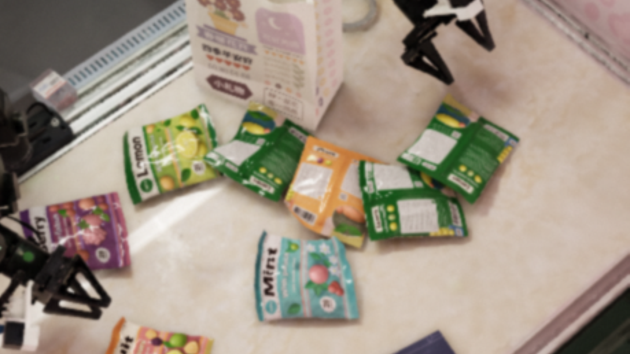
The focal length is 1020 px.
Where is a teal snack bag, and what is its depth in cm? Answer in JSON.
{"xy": [310, 286], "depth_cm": 148.1}
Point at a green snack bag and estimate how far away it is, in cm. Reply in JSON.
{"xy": [258, 159], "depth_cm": 157.6}
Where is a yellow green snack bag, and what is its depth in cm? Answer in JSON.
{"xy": [151, 168], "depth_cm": 158.5}
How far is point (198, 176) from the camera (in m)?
1.591
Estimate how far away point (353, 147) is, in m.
1.631
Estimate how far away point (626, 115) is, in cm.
164.0
